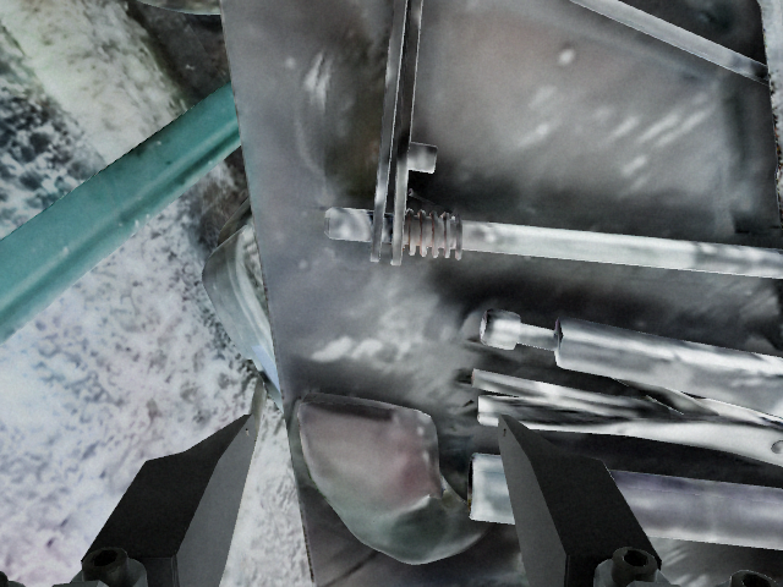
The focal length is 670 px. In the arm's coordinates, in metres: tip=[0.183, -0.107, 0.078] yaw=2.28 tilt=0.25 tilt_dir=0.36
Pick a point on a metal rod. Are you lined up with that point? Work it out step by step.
Metal rod: pixel (549, 246)
Going straight down, the gripper lands at: (408, 241)
Error right in the image ≈ 0.050 m
Error up in the image ≈ -0.002 m
Image right, in the arm's axes = (cos(yaw), sin(yaw)) = (cos(2.28), sin(2.28)) = (-0.651, 0.759)
Image up, in the arm's axes = (-sin(yaw), cos(yaw)) = (-0.759, -0.651)
Move = error right × image right + error up × image up = 0.050 × (-0.651, 0.759) + (-0.002) × (-0.759, -0.651) = (-0.031, 0.039) m
Goal = tip + move = (0.183, -0.107) + (-0.031, 0.039) = (0.152, -0.068) m
Distance to move = √((-0.031)² + 0.039²) = 0.050 m
Lined up (within 0.02 m)? 0.050 ≥ 0.02, so no
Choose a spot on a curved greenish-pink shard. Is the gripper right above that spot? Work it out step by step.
Curved greenish-pink shard: pixel (389, 500)
Going straight down, the gripper lands at: (408, 241)
Error right in the image ≈ -0.005 m
Error up in the image ≈ -0.110 m
Image right, in the arm's axes = (cos(yaw), sin(yaw)) = (cos(2.28), sin(2.28)) = (-0.651, 0.759)
Image up, in the arm's axes = (-sin(yaw), cos(yaw)) = (-0.759, -0.651)
Move = error right × image right + error up × image up = -0.005 × (-0.651, 0.759) + (-0.110) × (-0.759, -0.651) = (0.087, 0.068) m
Goal = tip + move = (0.183, -0.107) + (0.087, 0.068) = (0.270, -0.039) m
Distance to move = √(0.087² + 0.068²) = 0.110 m
Lined up (within 0.02 m)? 0.110 ≥ 0.02, so no
